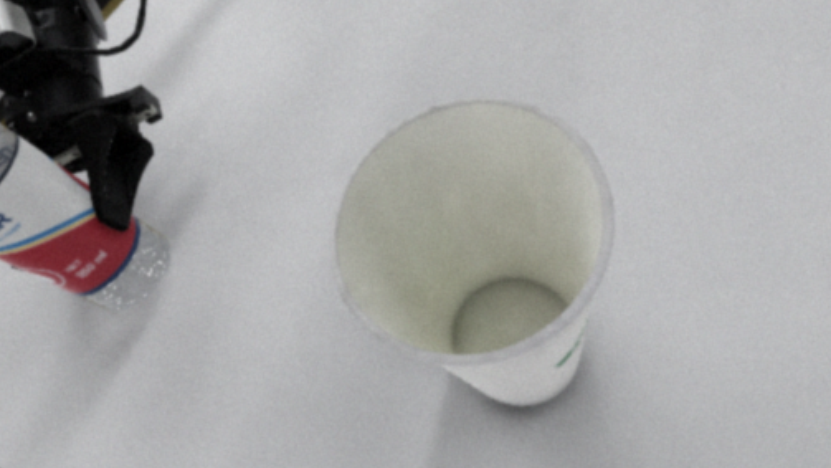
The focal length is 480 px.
Prompt: In the real world, how wide is the white paper cup near 496,234?
Response: 8.2 centimeters

Prompt: Tell me the distance from the viewpoint to the white paper cup near 496,234.
Response: 21.3 centimeters

